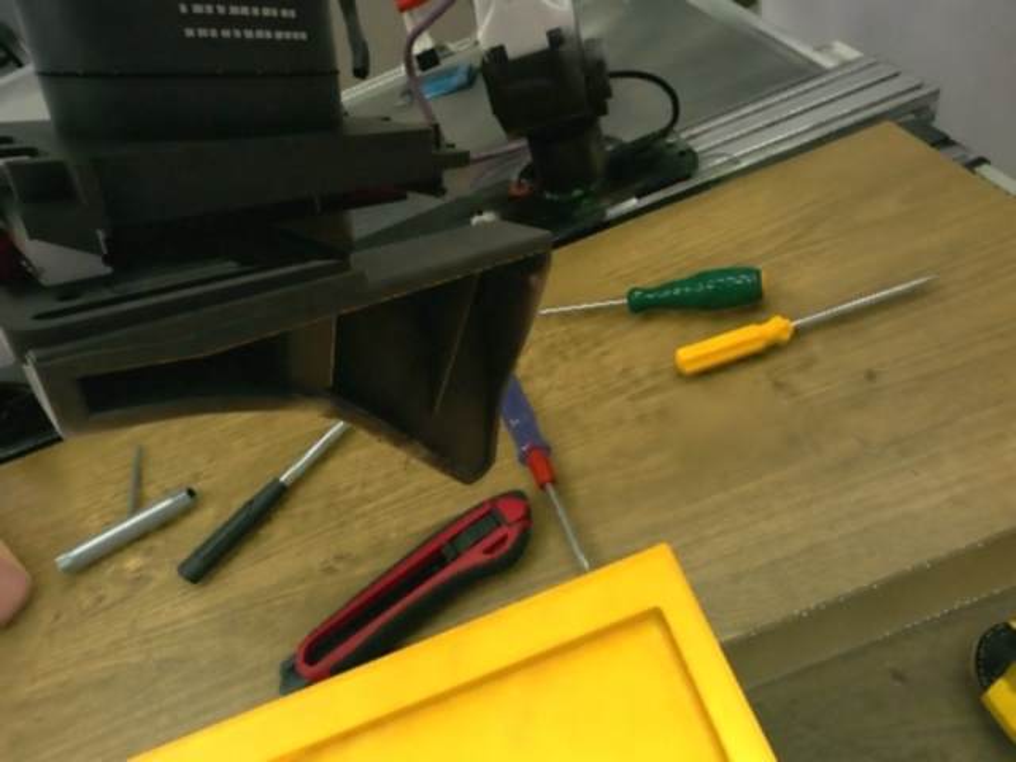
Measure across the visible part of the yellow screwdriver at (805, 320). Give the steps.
Physical size: about 15.8 cm
Edge pixels: (676, 365), (937, 276)
Size in the image = sqrt((937 - 676)^2 + (365 - 276)^2) = 276 px
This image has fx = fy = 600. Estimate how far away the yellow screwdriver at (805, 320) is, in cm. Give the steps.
Distance from the camera = focal length * physical size / size in the image = 600 * 15.8 / 276 = 34.3 cm
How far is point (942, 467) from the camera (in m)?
0.292
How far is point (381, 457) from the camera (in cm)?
41.4
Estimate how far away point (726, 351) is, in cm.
36.3
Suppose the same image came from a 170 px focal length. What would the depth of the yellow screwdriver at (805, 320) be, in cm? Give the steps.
Distance from the camera = focal length * physical size / size in the image = 170 * 15.8 / 276 = 9.7 cm
